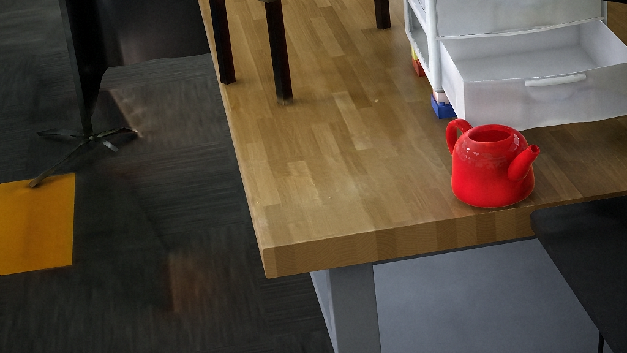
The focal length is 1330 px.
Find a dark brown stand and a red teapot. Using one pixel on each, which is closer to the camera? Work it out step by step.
Dark brown stand: pixel (281, 95), depth ≈ 220.4 cm
Red teapot: pixel (484, 154), depth ≈ 174.6 cm
Comparison: 174.6 < 220.4
Closer: red teapot
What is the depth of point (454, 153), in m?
1.784
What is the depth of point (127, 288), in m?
3.222
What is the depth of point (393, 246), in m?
1.760
